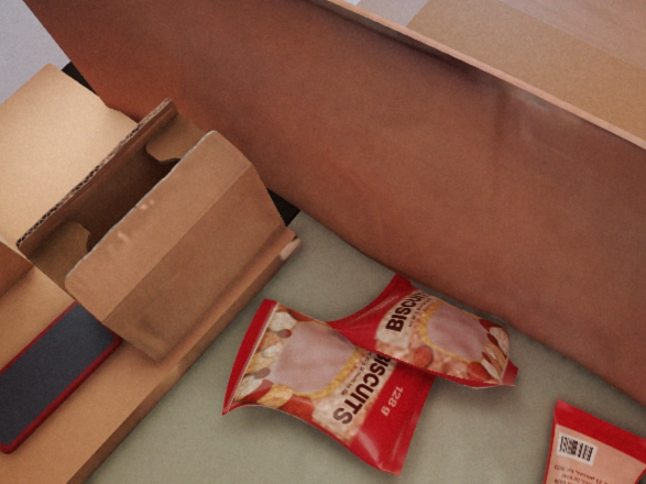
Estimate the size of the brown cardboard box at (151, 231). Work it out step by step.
Physical size ≈ 19.9 cm
Edges: (83, 307), (231, 144)
Size in pixels = √((231 - 83)² + (307 - 144)²) = 220 px
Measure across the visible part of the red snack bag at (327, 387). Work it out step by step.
Physical size ≈ 20.2 cm
Edges: (237, 354), (418, 420)
Size in pixels = √((418 - 237)² + (420 - 354)²) = 193 px
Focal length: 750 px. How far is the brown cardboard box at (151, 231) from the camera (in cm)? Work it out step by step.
Depth = focal length · physical size / size in pixels = 750 · 19.9 / 220 = 67.8 cm
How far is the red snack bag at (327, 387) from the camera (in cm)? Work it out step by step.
Depth = focal length · physical size / size in pixels = 750 · 20.2 / 193 = 78.5 cm
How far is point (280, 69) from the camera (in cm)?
64.6
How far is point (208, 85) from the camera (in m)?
0.76
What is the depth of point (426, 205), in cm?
69.7
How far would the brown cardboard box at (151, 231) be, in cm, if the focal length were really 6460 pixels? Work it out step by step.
Depth = focal length · physical size / size in pixels = 6460 · 19.9 / 220 = 584.3 cm
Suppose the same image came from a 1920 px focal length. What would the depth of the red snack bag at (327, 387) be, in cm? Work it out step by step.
Depth = focal length · physical size / size in pixels = 1920 · 20.2 / 193 = 201.0 cm
